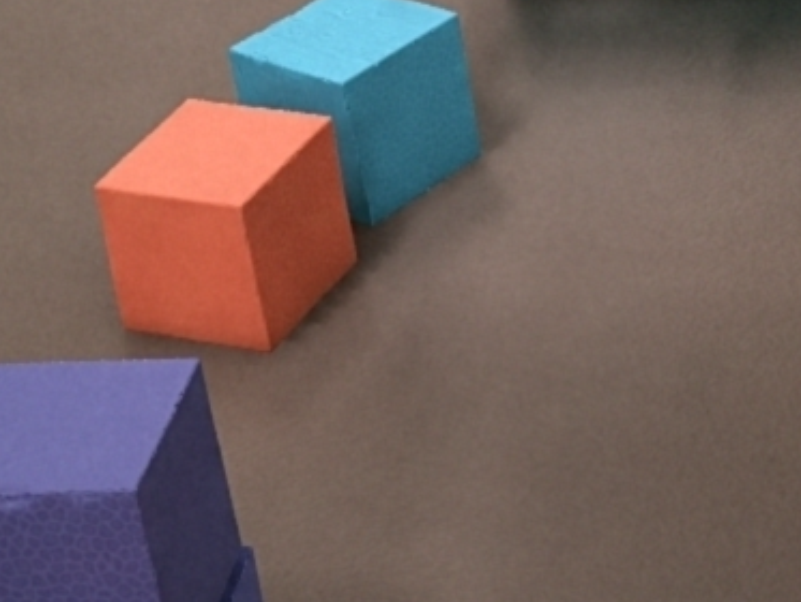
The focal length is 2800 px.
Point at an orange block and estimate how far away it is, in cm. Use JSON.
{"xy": [226, 196], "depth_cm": 91.9}
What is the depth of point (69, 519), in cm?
67.1
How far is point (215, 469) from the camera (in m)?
0.723
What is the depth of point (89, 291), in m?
0.990
